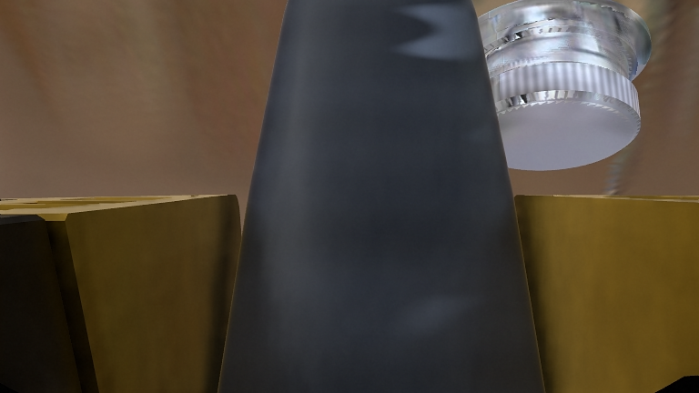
Give me the range from the camera to the surface at (375, 2). (in centimetres) Number only.
Answer:
9.3
Need to know the nearer one: the surface at (201, 325) or the surface at (456, 7).
Answer:
surface at (201, 325)
Distance from the surface at (375, 2) to the surface at (456, 7), in centimetres? Number only.
Answer:
1.3
What depth would a depth sensor at the camera report for the surface at (420, 93), in centimetres? Number only.
Answer:
8.6
More than 17cm between the camera and the surface at (299, 316)? (Y/N)
Answer:
N
What's the distance to the surface at (308, 376) from the camera position, in centimetres? Number only.
Answer:
7.0
What's the z-distance of the surface at (535, 201) from the camera, in centimetres? Number only.
Answer:
8.4
